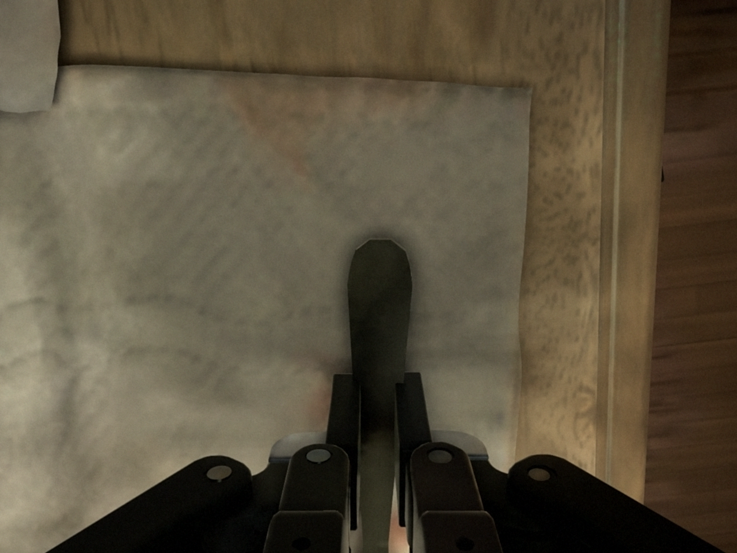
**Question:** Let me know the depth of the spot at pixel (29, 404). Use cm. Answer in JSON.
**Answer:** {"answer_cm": 18.7}

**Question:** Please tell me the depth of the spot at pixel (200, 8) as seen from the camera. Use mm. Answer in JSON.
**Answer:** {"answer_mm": 157}

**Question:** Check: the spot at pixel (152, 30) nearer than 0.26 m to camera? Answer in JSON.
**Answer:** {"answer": true}

